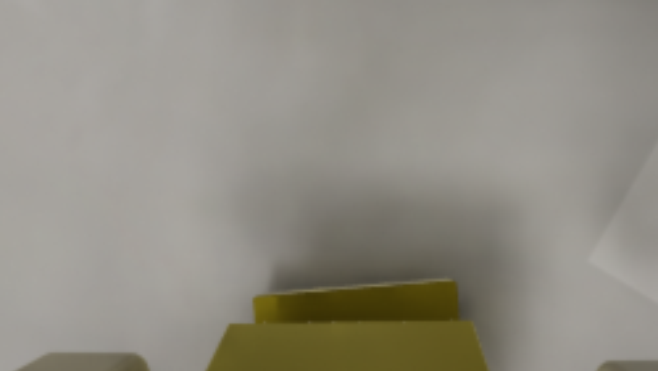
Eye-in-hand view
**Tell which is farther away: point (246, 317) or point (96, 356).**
The more distant is point (246, 317).

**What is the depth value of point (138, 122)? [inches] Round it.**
Estimated at 5 in.

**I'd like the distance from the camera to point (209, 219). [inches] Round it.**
About 5 in.

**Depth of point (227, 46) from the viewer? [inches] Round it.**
That's 5 in.

